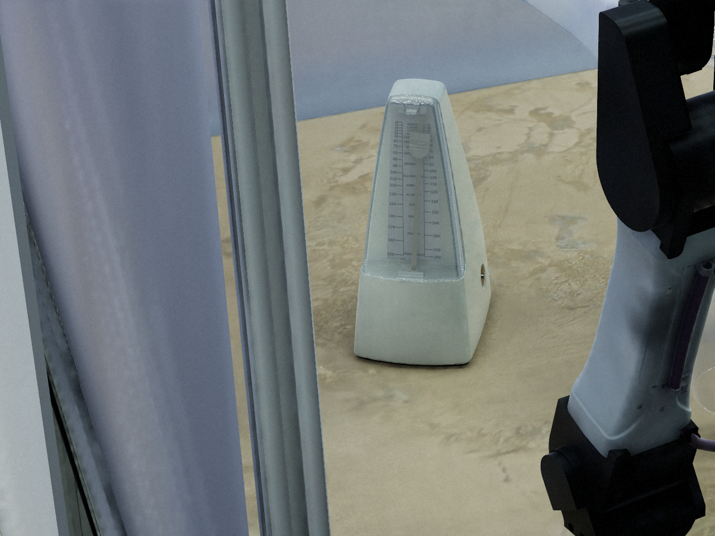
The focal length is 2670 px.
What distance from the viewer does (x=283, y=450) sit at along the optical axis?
1.26 meters

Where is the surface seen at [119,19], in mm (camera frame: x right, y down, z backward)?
(-126, -132, -1419)

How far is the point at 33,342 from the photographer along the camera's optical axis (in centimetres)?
120.9

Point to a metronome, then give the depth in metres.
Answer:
[422,309], 1.994 metres

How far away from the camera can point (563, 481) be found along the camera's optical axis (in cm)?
166.9

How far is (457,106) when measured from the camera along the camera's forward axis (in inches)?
93.15

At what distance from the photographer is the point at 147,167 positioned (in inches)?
55.89

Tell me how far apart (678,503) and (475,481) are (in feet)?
0.72

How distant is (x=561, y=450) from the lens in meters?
1.68

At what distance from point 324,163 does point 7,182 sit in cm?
112.5

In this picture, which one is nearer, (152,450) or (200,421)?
(200,421)

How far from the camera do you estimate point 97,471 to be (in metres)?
2.00

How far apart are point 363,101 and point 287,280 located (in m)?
1.20

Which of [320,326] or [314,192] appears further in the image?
[314,192]

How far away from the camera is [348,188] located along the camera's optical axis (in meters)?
2.25

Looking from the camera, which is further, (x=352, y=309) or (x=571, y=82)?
(x=571, y=82)

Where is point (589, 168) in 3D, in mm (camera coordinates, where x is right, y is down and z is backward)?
(196, -84, -2258)

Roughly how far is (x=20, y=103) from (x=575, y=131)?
1.586 feet
